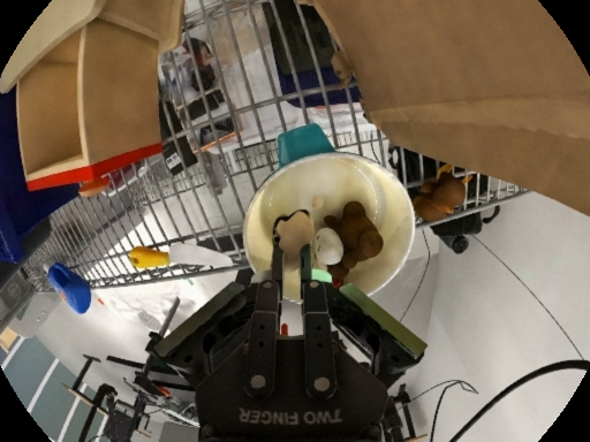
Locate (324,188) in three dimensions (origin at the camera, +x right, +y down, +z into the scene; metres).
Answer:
(0.026, -0.029, 0.197)

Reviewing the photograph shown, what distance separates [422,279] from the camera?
1187 millimetres

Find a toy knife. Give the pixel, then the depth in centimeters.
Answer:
(190, 252), 22.5 centimeters

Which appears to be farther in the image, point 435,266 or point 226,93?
point 435,266

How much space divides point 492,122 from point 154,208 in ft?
4.025

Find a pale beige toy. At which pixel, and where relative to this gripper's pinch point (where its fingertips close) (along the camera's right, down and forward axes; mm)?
(284, 230), offset (-6, -17, -10)

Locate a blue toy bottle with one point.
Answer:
(67,280)

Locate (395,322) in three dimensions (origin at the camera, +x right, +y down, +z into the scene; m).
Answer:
(0.050, 0.051, 0.098)

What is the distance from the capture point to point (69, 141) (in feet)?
0.448

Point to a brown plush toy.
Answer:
(428, 202)

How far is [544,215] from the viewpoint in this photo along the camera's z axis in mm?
338

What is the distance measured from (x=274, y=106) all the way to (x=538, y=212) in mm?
791

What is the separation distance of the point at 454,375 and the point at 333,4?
5.740 ft

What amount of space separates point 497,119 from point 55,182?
10.12 inches

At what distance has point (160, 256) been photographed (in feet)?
0.725

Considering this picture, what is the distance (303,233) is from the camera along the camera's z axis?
151mm

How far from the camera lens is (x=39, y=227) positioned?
0.615ft

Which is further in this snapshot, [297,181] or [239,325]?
[297,181]

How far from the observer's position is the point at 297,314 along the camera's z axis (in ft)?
4.265

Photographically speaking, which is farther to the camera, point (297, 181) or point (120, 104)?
point (297, 181)

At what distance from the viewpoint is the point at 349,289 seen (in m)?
0.119
